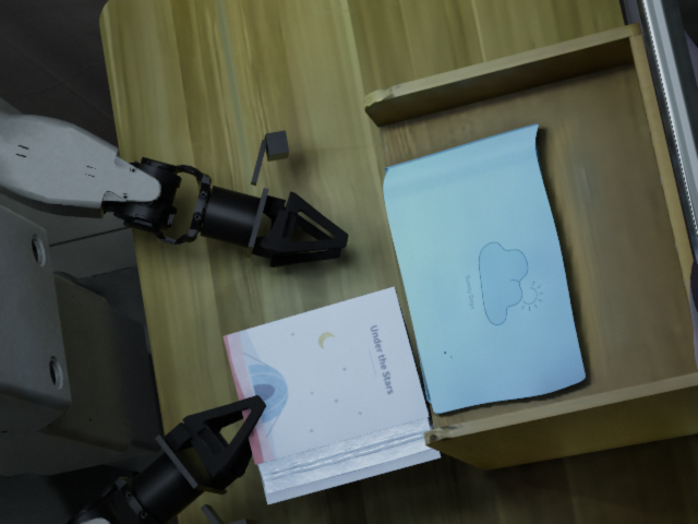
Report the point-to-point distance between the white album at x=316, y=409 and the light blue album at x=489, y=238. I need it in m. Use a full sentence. Measured in 3D, the distance from the white album at x=316, y=409 to the light blue album at x=489, y=238 is 0.27 m.
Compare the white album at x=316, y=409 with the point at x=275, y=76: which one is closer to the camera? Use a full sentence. When the white album at x=316, y=409 and the point at x=275, y=76 are compared by distance to the camera, the closer is the white album at x=316, y=409.
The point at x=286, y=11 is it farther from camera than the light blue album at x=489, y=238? Yep
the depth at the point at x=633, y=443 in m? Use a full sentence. Along the camera's viewing axis, the point at x=633, y=443 is 1.90 m out.
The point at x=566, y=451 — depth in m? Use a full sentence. Seen from the camera, the point at x=566, y=451 lies at a depth of 1.87 m.
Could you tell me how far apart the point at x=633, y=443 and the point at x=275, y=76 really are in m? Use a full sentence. The 3D distance between the point at x=633, y=443 and the point at x=275, y=76 comes to 0.60 m.
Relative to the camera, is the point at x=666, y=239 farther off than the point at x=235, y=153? Nope
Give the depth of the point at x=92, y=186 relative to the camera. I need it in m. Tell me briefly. The depth at the point at x=92, y=186 is 1.88 m.
